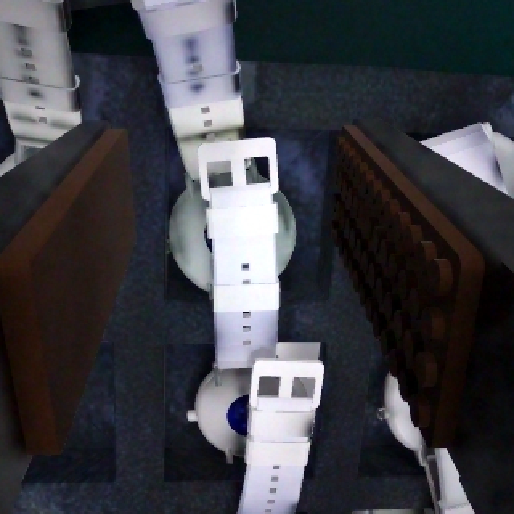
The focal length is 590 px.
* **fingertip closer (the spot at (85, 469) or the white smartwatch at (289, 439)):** white smartwatch at (289, 439)
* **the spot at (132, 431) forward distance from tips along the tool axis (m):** 0.078
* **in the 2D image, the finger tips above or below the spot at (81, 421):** above
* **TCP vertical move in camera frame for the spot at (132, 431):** down
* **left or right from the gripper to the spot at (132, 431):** left
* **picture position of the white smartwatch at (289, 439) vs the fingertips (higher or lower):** lower
